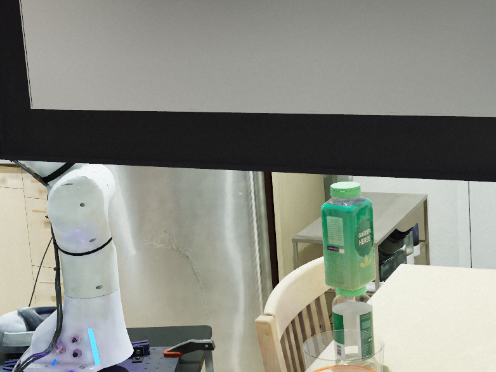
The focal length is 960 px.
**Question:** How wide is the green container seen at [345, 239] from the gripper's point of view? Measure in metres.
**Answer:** Approx. 0.10 m.

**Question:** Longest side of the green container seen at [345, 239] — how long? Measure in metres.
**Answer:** Approx. 0.17 m.

